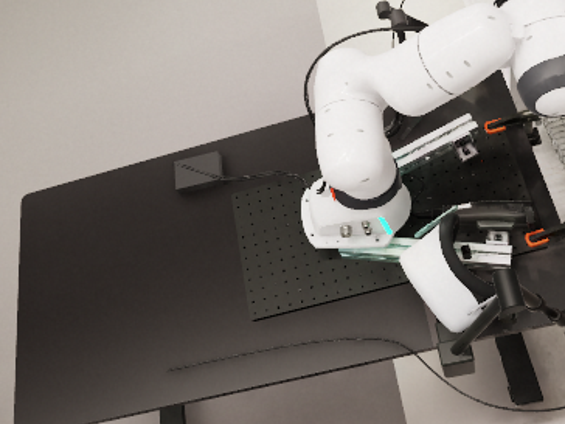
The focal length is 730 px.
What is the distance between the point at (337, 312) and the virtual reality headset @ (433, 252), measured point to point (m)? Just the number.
0.27
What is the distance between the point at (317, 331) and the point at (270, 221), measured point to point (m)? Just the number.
0.27
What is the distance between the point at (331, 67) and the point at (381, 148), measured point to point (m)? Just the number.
0.16
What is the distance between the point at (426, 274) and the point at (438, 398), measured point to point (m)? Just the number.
0.93
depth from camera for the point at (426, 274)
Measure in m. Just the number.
1.32
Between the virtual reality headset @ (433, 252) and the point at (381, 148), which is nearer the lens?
point at (381, 148)
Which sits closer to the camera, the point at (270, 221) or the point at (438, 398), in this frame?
point at (270, 221)
